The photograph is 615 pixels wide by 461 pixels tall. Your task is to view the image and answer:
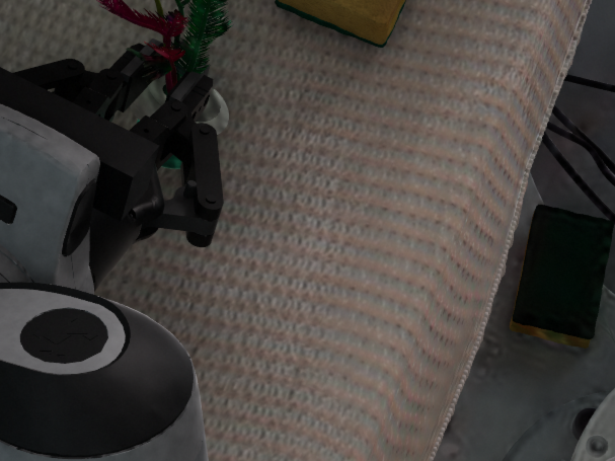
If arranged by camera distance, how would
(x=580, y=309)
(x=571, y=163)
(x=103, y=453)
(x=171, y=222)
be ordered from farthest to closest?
1. (x=571, y=163)
2. (x=580, y=309)
3. (x=171, y=222)
4. (x=103, y=453)

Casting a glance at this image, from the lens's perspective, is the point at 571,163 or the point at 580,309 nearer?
the point at 580,309

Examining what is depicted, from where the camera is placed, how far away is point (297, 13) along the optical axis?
1.196 m

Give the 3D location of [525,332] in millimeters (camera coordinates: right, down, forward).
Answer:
(170, 80, 1748)

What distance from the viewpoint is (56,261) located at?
0.906 m

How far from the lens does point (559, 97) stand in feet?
6.553

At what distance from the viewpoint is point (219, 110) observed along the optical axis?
1.108 m

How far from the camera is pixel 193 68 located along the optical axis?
3.524 ft

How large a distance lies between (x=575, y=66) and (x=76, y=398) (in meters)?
1.259

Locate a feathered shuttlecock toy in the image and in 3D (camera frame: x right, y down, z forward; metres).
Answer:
[170, 77], at (-0.066, -0.074, 1.082)

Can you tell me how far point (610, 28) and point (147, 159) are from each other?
116.2 cm

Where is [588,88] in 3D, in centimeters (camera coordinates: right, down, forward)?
(25.0, -12.7, 200.1)

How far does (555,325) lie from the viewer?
1724 millimetres

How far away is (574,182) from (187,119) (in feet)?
3.147

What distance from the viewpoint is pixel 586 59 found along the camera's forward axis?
2.010 m

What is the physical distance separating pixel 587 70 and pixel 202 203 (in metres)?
1.050

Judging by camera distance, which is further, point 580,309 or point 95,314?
point 580,309

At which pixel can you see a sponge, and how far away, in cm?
(567, 247), 174.5 cm

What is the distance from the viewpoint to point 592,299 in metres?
1.731
